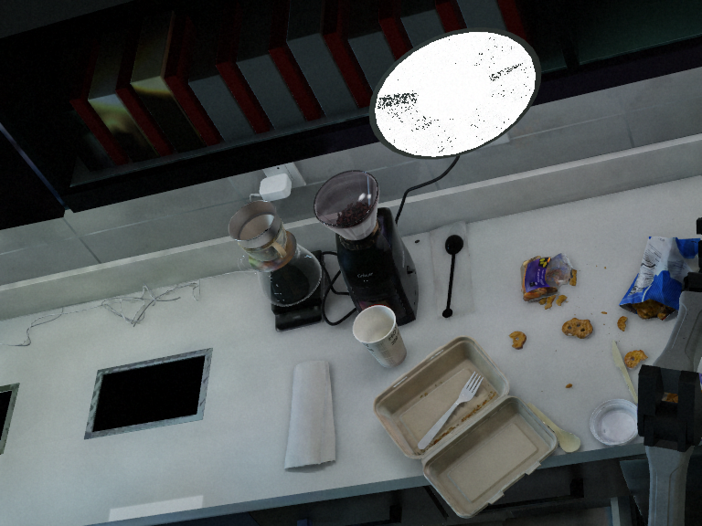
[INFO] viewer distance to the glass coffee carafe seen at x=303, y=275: 2.67 metres.
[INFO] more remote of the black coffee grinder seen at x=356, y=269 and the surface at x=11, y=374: The surface at x=11, y=374.
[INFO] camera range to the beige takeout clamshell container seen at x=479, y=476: 2.32 metres.
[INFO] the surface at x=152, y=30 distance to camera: 2.09 metres.
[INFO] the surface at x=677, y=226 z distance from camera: 2.51 metres.
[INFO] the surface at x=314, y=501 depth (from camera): 2.50 metres.
